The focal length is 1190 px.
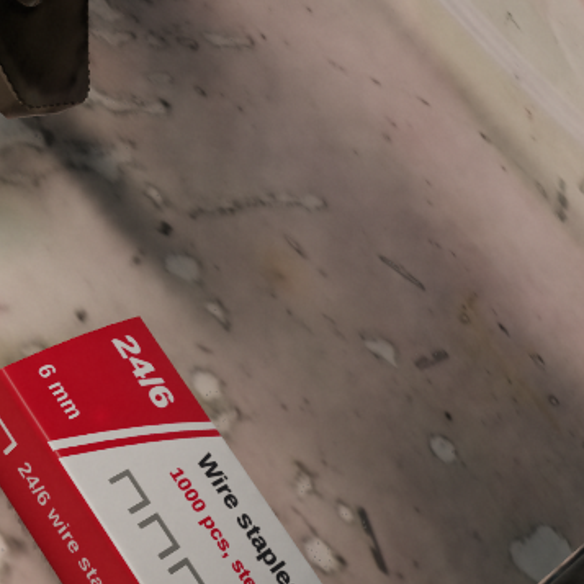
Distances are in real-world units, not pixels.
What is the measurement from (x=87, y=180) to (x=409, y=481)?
0.081 metres

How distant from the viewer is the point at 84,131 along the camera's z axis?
0.222 meters

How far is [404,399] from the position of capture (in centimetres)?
23.8

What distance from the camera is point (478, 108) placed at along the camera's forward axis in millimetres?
338

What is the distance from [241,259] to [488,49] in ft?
0.543

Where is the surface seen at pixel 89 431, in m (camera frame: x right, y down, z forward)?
(-0.028, 0.019, 0.161)

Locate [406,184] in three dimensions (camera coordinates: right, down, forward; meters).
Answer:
(0.027, -0.025, 0.288)

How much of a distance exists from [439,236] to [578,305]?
0.157 ft

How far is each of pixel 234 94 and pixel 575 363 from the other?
0.103 meters

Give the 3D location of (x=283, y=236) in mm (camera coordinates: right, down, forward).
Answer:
(-2, -11, 243)

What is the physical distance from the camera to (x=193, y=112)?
0.248 m

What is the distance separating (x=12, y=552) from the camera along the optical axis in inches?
6.27

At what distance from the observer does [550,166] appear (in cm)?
34.6

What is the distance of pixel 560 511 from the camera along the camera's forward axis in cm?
25.0

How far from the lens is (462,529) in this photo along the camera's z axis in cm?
22.6

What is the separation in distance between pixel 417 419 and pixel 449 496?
0.66 inches

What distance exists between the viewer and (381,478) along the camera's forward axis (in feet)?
0.719
